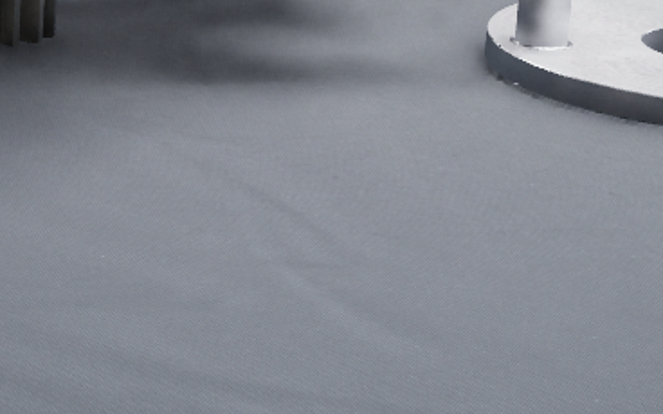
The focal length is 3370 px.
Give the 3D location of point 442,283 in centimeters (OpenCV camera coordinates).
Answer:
(2.4, 1.7, 73.8)

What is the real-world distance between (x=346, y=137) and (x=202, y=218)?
0.286 feet

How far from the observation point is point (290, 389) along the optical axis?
0.66m

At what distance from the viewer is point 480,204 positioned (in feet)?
2.63

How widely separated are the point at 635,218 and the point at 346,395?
0.16 m

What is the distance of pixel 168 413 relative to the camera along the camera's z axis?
64.6cm

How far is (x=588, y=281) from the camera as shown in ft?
2.45

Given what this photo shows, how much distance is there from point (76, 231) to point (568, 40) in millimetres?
223

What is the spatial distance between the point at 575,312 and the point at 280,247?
0.07 m

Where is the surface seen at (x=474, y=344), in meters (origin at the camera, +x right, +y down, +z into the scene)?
(0.030, 0.029, 0.699)

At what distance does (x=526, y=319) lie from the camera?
0.72 m

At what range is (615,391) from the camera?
67.7cm

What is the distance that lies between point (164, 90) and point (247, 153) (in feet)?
0.20

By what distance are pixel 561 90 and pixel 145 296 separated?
217mm

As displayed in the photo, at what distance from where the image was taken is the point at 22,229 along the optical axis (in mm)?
754

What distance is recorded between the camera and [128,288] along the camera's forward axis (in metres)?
0.72

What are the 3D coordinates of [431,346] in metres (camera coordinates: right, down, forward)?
(0.021, 0.029, 0.696)

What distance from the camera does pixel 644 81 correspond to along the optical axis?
89.7 centimetres
